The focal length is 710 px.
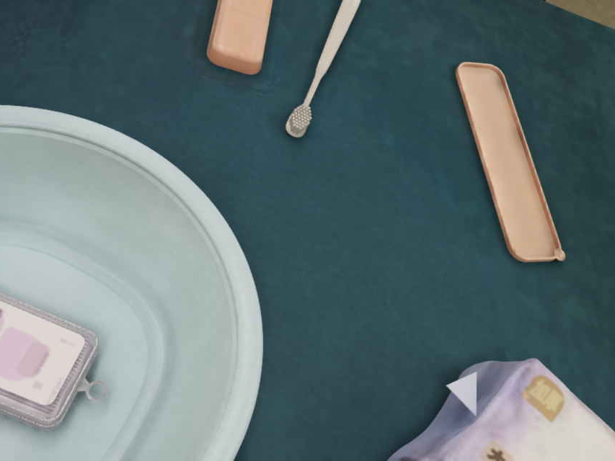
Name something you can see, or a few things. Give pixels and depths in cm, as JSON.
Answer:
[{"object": "pink toothbrush case", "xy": [237, 44], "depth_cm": 56.4}, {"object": "clear floss pick box", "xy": [25, 351], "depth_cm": 40.2}, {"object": "white toothbrush", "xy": [341, 22], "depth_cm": 62.3}]

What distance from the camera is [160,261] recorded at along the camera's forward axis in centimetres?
44.5

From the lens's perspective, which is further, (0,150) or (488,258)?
(488,258)

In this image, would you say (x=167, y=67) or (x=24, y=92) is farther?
(x=167, y=67)

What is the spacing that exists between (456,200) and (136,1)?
30.4cm

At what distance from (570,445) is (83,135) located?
0.340 m

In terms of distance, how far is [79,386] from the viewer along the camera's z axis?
16.20 inches

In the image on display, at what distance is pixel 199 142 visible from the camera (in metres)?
0.533

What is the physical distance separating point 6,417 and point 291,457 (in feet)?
0.557

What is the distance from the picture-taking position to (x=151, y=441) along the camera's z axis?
0.413 meters

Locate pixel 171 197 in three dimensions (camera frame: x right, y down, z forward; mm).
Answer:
(-79, -19, 415)

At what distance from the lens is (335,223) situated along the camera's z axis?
0.539m

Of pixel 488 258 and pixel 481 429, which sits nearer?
pixel 481 429

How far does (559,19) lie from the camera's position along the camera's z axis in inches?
29.08

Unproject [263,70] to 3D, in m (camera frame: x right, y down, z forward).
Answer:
(-0.036, -0.130, 0.582)

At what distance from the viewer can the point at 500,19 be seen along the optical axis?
70.7 cm

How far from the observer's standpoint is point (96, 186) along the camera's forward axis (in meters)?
0.431

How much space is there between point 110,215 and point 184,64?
6.68 inches
